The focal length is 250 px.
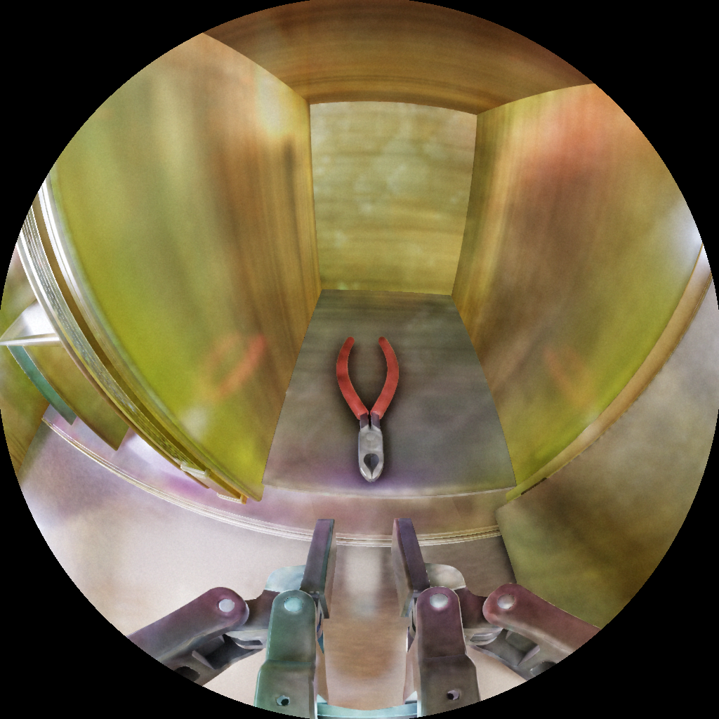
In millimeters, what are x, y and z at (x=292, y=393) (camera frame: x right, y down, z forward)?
(-51, 26, 184)

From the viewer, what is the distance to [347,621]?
0.264 feet

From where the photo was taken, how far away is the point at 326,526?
0.080 metres

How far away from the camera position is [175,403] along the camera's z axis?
66mm

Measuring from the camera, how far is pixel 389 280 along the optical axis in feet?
0.949

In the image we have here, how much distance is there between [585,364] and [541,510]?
7.1 centimetres

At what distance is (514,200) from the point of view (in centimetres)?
12.8

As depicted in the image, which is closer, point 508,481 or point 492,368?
point 508,481

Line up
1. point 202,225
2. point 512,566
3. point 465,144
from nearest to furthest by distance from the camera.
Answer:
point 202,225 → point 512,566 → point 465,144

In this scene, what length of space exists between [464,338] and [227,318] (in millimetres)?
211

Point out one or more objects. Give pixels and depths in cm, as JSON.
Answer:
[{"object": "wire cutters", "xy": [373, 437], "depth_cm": 14.7}]

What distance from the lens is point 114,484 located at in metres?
0.117

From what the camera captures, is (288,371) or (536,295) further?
(288,371)

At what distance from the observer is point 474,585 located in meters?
0.091

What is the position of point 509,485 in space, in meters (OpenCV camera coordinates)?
(0.096, 0.081, 0.127)

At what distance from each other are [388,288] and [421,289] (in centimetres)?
4.1

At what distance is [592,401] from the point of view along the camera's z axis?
0.246ft

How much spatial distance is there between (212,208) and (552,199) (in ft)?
0.554
